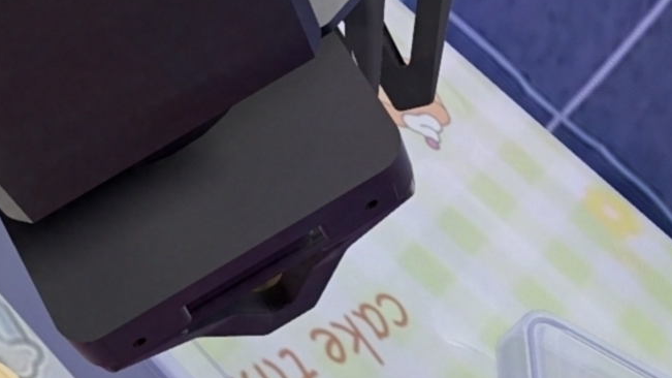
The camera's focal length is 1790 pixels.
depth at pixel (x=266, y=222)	292 mm
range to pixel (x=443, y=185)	823 mm
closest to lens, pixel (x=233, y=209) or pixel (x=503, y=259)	pixel (x=233, y=209)
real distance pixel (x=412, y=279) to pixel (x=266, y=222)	463 mm
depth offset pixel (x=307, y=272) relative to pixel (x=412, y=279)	-387 mm
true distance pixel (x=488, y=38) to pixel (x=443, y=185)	143 mm
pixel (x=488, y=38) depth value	940 mm
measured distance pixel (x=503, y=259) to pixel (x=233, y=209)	523 mm
